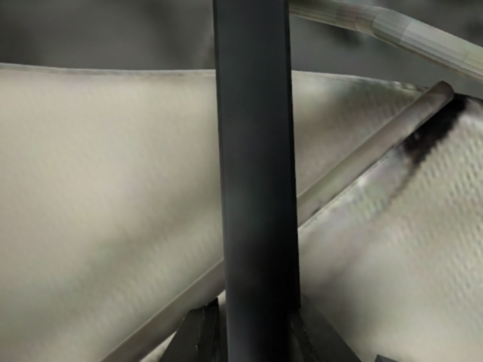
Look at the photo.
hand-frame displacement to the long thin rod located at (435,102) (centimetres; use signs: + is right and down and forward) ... (4, -4, 3)
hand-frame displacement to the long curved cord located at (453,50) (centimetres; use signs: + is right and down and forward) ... (4, -5, 2)
